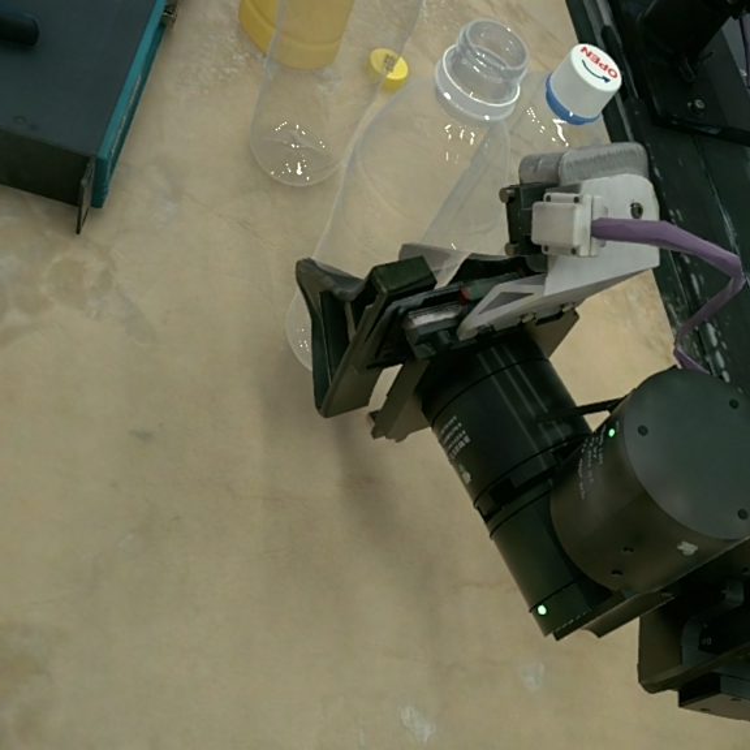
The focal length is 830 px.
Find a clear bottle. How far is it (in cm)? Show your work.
Pixel: (434, 180)
Edges: (365, 128), (507, 182)
Size in pixels = sqrt((507 - 365)**2 + (182 - 128)**2) = 152 px
Real size ~ 5.9 cm
Depth = focal length * real size / size in pixels = 830 * 5.9 / 152 = 32.2 cm
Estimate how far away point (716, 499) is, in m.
0.242
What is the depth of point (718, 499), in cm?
24.3
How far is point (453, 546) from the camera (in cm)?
45.5
